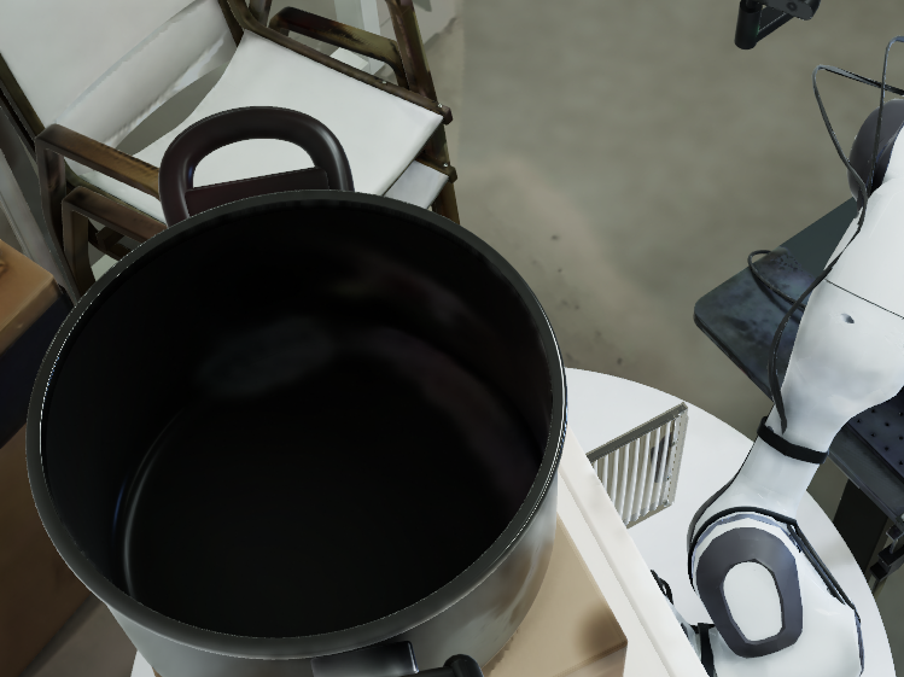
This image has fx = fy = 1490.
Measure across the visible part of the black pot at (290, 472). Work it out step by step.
Real span ≈ 26.6 cm
Edges: (84, 293), (526, 615)
Span in the image = sqrt((526 - 84)^2 + (615 - 293)^2) = 547 px
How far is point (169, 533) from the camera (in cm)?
80.1
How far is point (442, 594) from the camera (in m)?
0.647
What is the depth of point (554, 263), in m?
2.984
